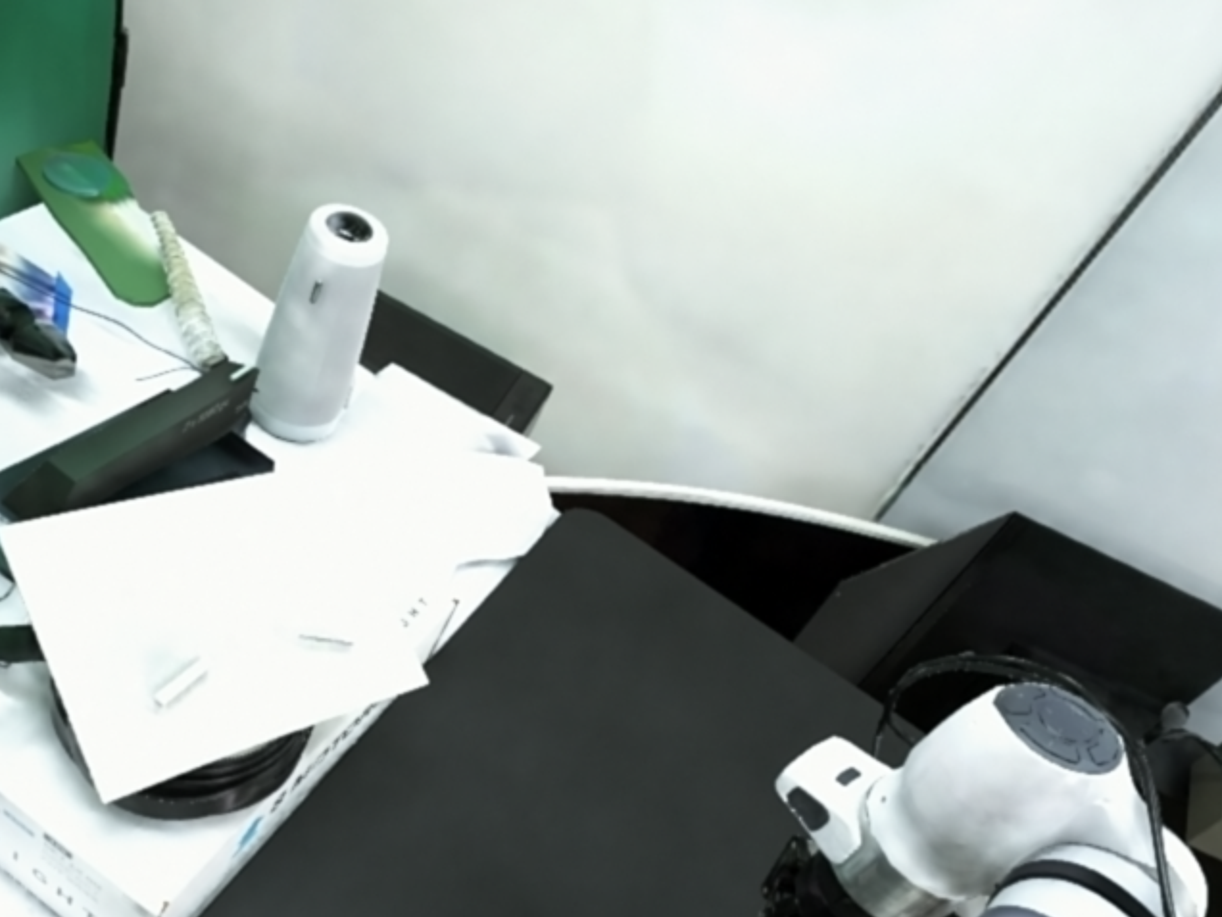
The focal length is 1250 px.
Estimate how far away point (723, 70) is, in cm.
179.7
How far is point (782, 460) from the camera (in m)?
2.162
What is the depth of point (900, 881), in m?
0.759
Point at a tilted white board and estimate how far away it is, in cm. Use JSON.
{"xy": [150, 621], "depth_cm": 93.1}
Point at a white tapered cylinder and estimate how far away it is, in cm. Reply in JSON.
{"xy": [327, 287], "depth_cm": 125.7}
